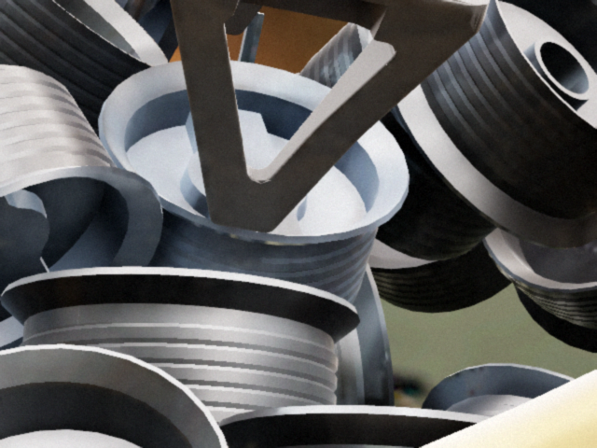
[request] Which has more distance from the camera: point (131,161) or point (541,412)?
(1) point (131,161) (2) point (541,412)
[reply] (1)
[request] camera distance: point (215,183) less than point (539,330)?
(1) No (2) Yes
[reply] (2)
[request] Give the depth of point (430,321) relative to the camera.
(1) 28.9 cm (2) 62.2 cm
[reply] (2)
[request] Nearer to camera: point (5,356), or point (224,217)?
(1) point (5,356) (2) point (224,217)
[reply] (1)
